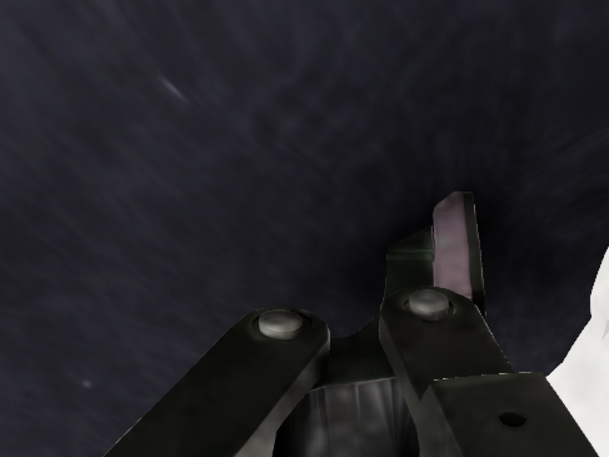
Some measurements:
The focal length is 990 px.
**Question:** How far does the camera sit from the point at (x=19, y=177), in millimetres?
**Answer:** 138

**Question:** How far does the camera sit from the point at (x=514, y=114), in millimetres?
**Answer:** 150

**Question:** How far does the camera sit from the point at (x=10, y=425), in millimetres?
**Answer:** 175

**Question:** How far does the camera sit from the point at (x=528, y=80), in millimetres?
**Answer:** 142

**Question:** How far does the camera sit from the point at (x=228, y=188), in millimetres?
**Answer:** 131

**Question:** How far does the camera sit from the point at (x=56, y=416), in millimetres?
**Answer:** 176

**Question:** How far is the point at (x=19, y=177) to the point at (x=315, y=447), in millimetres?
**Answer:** 56

